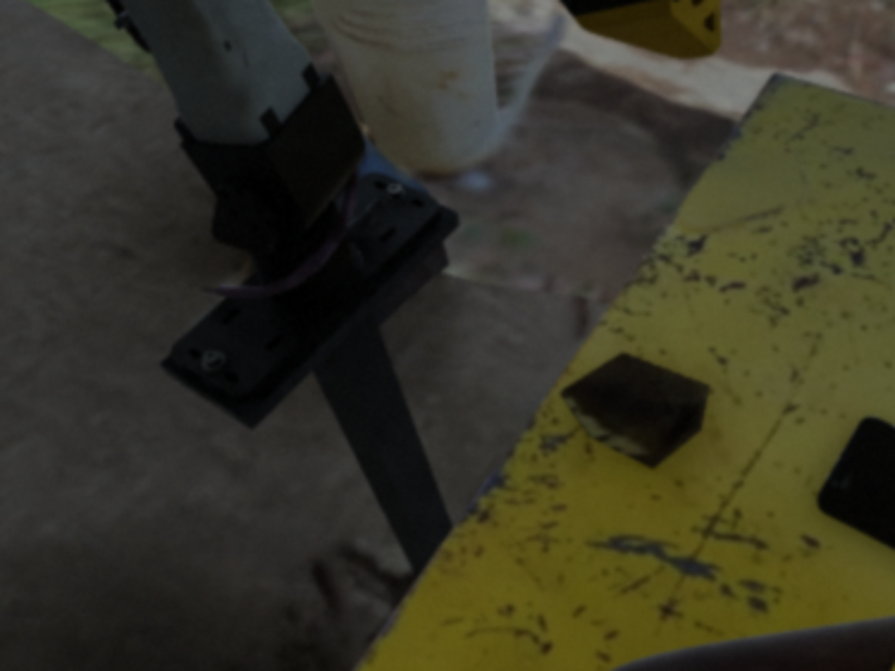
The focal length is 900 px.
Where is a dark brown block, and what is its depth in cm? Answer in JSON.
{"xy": [633, 407], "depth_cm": 51.0}
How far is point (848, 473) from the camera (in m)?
0.506
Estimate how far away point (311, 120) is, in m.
0.482
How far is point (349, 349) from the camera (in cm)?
64.4
